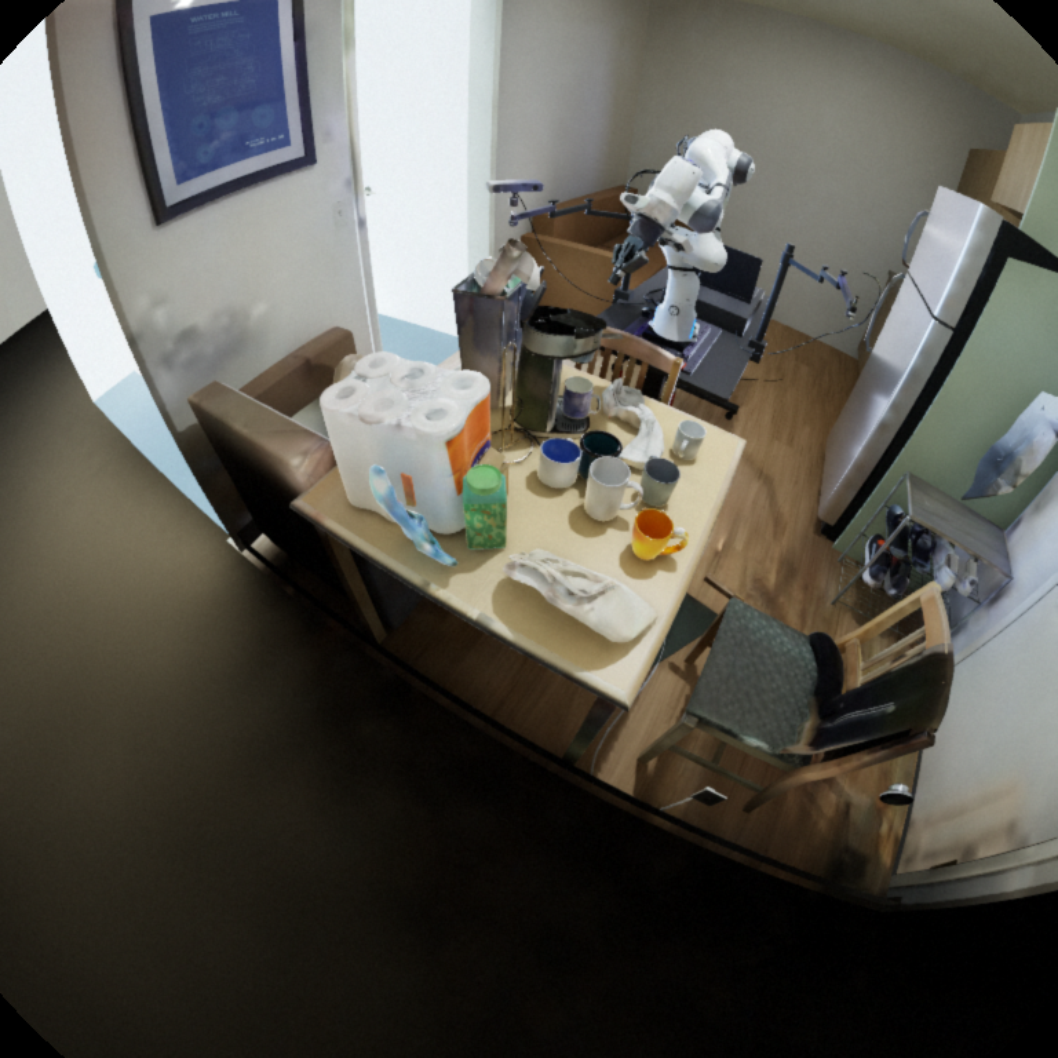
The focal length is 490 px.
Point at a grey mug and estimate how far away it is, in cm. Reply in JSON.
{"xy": [660, 492], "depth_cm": 109.9}
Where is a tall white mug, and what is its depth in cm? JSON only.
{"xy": [615, 478], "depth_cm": 110.0}
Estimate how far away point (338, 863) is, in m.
1.220
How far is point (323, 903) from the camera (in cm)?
112.5
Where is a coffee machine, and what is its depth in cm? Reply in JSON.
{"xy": [542, 343], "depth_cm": 105.7}
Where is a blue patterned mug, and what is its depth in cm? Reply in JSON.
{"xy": [572, 401], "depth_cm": 125.6}
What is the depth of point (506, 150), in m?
2.088
